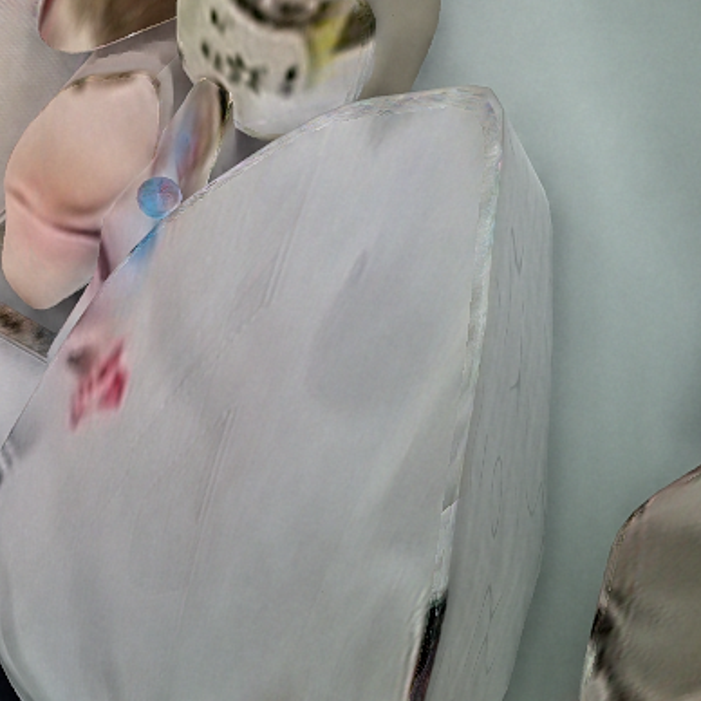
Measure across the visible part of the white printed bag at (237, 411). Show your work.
Physical size ≈ 19.9 cm
Edges: (22, 411), (549, 411)
Size in the image = 549 − 22 = 527 px
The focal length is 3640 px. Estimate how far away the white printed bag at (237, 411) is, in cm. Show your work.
Distance from the camera = focal length × physical size / size in the image = 3640 × 19.9 / 527 = 137.4 cm
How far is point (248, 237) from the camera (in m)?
1.361
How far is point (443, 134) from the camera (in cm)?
136.2
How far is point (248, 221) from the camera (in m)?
1.364
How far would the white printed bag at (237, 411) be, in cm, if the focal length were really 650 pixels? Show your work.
Distance from the camera = focal length × physical size / size in the image = 650 × 19.9 / 527 = 24.5 cm
